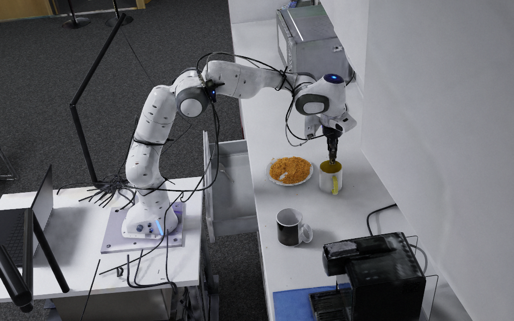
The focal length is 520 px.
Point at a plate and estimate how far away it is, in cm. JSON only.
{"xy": [285, 175], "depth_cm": 202.4}
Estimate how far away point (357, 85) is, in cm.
253.9
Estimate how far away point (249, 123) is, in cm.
234.9
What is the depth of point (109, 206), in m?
2.19
